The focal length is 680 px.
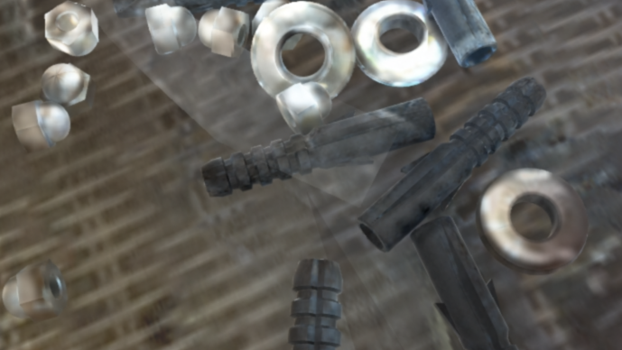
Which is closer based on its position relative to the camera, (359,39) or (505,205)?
(505,205)

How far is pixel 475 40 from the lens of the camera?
0.157 meters

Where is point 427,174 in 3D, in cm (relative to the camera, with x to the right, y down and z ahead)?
(2.5, 0.0, 14.5)

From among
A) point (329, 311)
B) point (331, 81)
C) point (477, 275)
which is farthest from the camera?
point (331, 81)

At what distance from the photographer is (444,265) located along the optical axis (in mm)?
138

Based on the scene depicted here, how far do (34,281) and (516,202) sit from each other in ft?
0.339

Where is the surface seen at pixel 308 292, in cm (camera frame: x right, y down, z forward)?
(0.0, 2.0, 11.5)

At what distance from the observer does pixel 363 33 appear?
0.548ft

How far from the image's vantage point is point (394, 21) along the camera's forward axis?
0.166 m

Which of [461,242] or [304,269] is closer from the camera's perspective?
[304,269]

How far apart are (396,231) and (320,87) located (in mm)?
37

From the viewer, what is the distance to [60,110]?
15.4 centimetres

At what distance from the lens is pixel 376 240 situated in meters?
0.149

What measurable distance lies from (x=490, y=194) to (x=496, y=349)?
0.033 m

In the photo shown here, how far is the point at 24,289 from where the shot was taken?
0.448ft

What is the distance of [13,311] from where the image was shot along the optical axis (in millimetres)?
138

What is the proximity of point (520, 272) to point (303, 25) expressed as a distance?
2.86 inches
